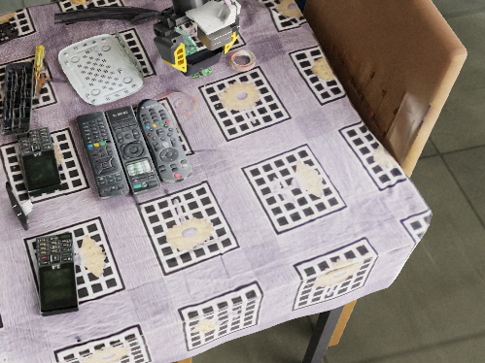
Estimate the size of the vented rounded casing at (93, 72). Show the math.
Real size ~ 12.7 cm
Endpoints: (70, 84), (133, 53)
Apparent size = sqrt((133 - 70)**2 + (84 - 53)**2) = 70 px
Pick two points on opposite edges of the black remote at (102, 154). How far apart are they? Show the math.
Real size ~ 4.9 cm
Endpoints: (88, 159), (116, 150)
Apparent size = sqrt((116 - 88)**2 + (159 - 150)**2) = 29 px
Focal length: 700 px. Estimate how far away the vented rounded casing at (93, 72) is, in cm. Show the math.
Depth = focal length * real size / apparent size = 700 * 12.7 / 70 = 127.0 cm
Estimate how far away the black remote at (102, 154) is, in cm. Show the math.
Depth = focal length * real size / apparent size = 700 * 4.9 / 29 = 118.3 cm
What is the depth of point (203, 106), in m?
1.23
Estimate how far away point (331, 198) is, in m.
1.10
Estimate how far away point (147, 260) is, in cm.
105.3
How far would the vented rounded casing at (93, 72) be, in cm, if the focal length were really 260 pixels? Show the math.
Depth = focal length * real size / apparent size = 260 * 12.7 / 70 = 47.2 cm
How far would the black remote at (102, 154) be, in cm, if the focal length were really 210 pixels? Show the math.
Depth = focal length * real size / apparent size = 210 * 4.9 / 29 = 35.5 cm
